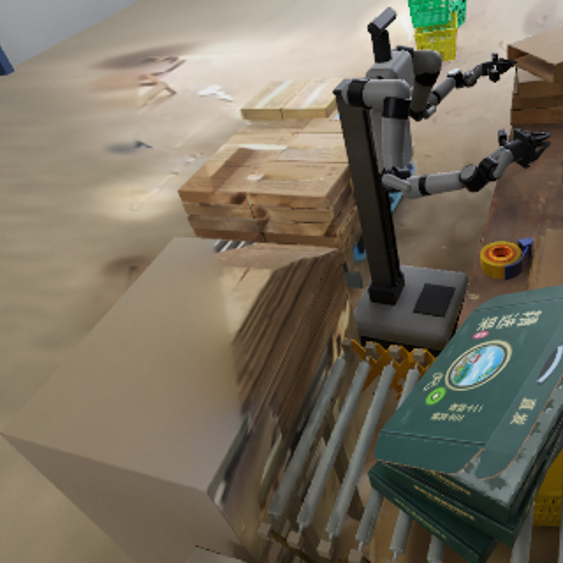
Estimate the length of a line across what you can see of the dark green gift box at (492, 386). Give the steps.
Actual span ≈ 51.9 cm
Edges: (441, 485), (546, 286)
Span in pixels = √((546 - 441)² + (485 - 286)²) = 225 px
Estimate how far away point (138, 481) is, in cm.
124.1
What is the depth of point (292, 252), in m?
1.72
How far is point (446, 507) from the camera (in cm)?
114.0
